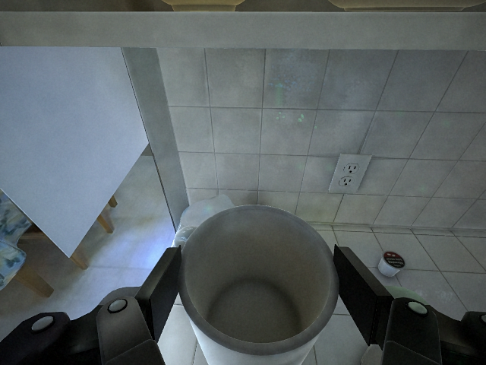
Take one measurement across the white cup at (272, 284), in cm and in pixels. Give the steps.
True span ≈ 7.8 cm
Opposite edges: (177, 284), (339, 284)
Span in the image = 339 - 177 = 162 px
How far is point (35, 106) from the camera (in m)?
0.273
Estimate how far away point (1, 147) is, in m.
0.235
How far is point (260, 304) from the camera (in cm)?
18.6
